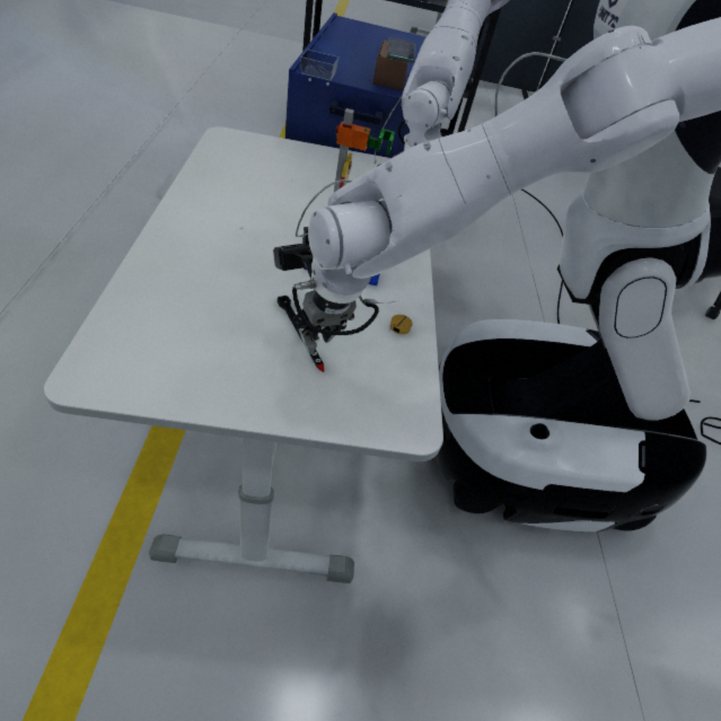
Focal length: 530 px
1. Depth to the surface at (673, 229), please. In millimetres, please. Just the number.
965
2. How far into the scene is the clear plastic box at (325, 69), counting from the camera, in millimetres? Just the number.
1392
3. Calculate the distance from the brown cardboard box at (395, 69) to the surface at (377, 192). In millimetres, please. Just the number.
940
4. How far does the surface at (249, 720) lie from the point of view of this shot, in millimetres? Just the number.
1103
